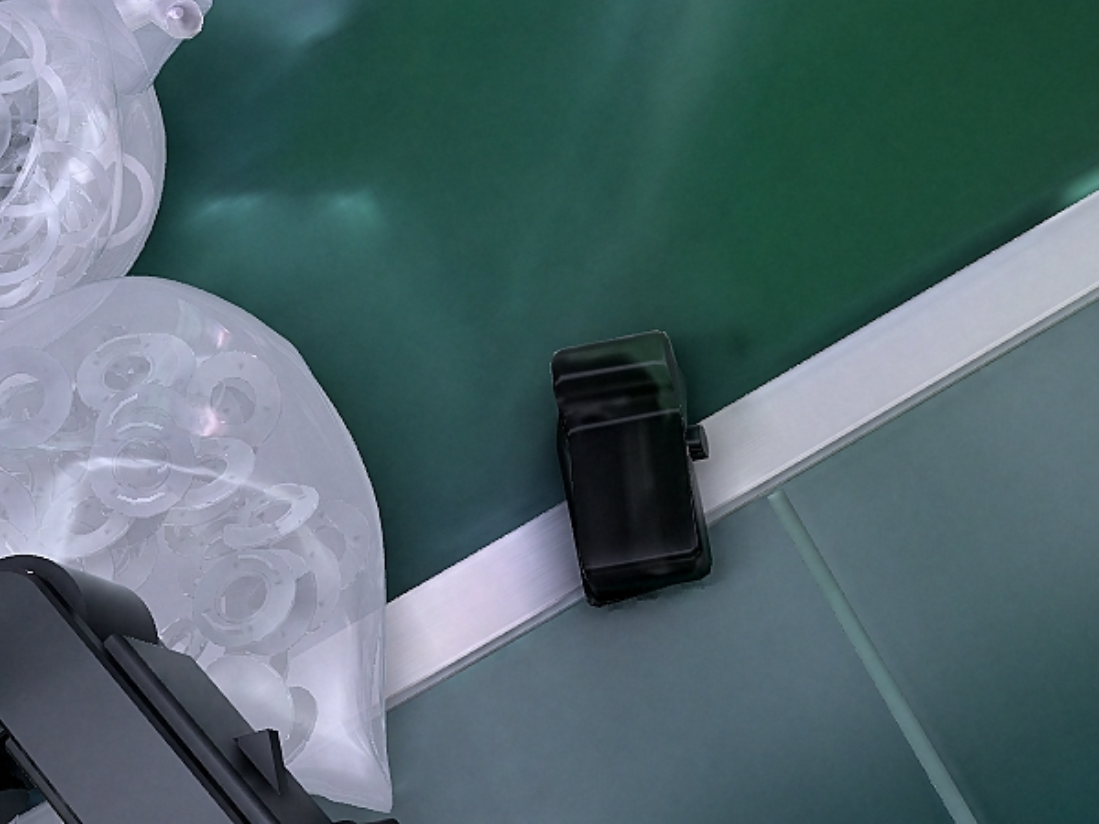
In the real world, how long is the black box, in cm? 11.1
